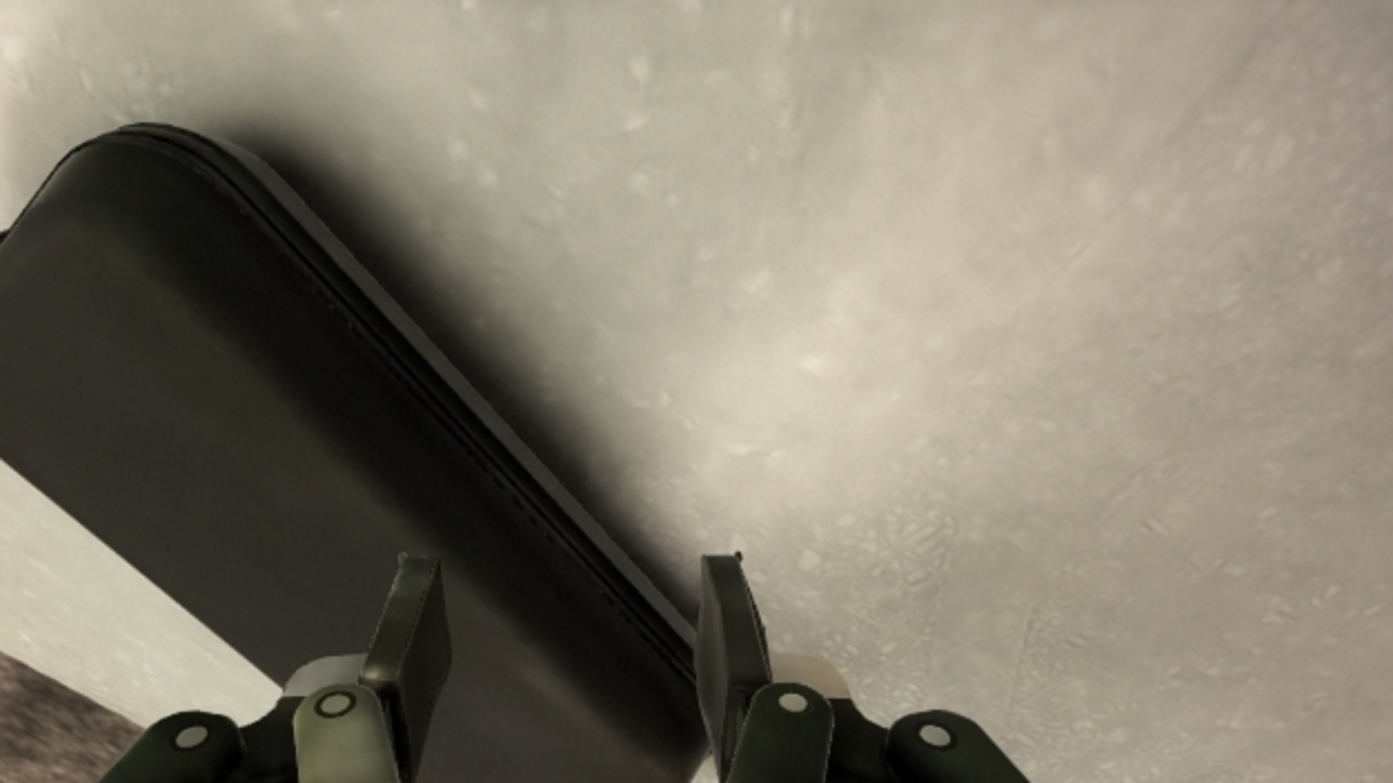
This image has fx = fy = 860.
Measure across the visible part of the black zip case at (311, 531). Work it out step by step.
Actual span ≈ 10.1 cm
Endpoints: (206, 628), (471, 385)
Apparent span = sqrt((471 - 206)^2 + (628 - 385)^2) = 360 px
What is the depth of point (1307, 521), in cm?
21.6
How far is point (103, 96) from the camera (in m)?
0.215
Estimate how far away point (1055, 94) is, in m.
0.173
